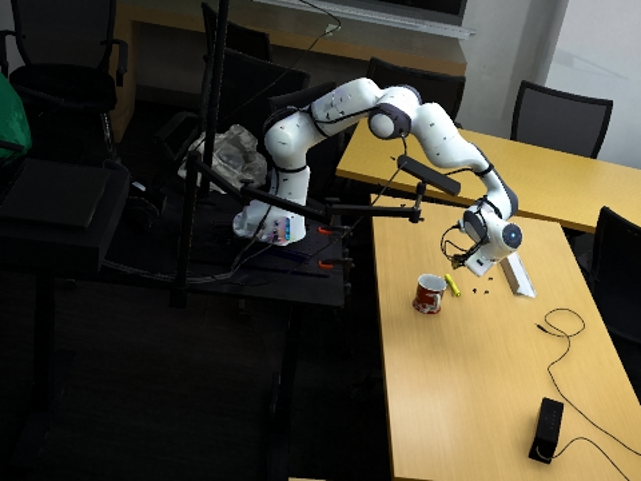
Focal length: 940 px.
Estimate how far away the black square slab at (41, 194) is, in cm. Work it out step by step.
Real span ~ 24.4 cm
Edge pixels: (10, 190), (98, 202)
Span in the image = sqrt((98 - 10)**2 + (202 - 190)**2) = 89 px
Distance = focal length * real span / span in the image = 940 * 24.4 / 89 = 257.7 cm
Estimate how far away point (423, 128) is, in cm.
257.3
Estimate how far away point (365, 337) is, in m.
4.052
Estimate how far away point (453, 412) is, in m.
2.540
